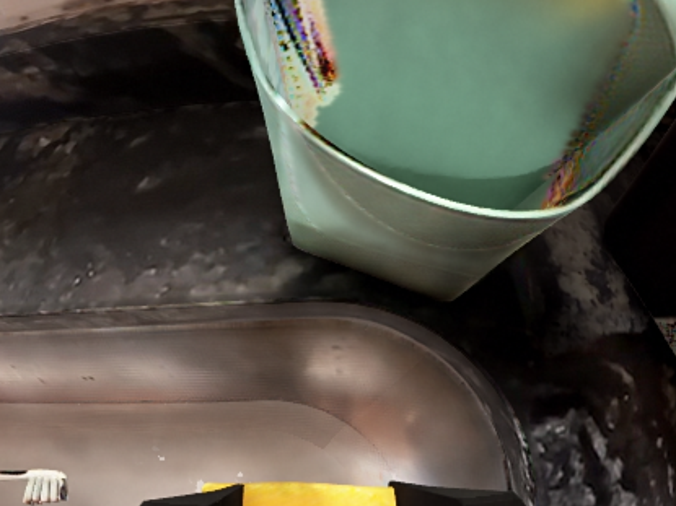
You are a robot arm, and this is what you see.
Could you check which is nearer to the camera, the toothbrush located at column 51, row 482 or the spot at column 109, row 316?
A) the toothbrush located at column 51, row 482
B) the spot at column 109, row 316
B
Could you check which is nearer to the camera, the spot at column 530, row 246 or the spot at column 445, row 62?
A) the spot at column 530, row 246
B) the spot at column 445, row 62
B
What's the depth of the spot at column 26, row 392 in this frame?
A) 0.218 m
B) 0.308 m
A
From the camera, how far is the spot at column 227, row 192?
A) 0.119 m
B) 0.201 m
B
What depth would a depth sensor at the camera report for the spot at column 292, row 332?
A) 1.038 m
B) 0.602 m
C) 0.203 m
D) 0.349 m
C
